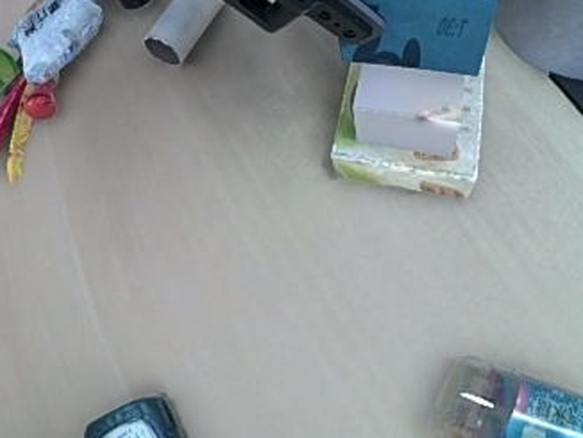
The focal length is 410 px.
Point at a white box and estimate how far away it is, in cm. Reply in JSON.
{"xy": [403, 113], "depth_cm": 22.4}
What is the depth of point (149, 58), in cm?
39.6
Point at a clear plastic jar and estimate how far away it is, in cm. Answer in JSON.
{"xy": [492, 406], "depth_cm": 17.1}
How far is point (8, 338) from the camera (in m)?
0.296
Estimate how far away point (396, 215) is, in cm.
28.2
